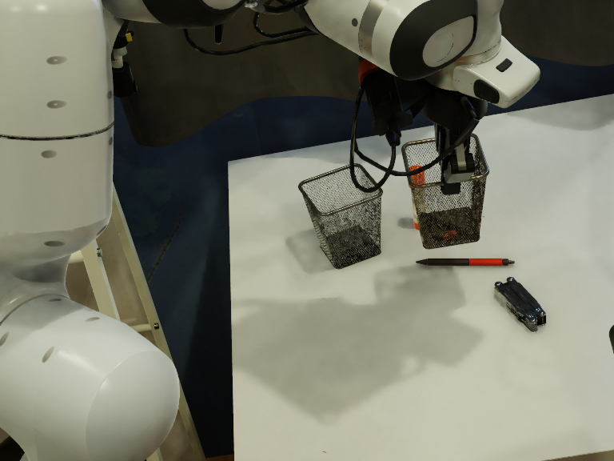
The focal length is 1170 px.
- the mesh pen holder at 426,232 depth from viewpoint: 5 ft.
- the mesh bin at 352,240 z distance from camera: 5 ft.
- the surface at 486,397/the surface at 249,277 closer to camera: The surface at 486,397.
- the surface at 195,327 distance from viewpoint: 7 ft.
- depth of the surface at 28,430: 3 ft.
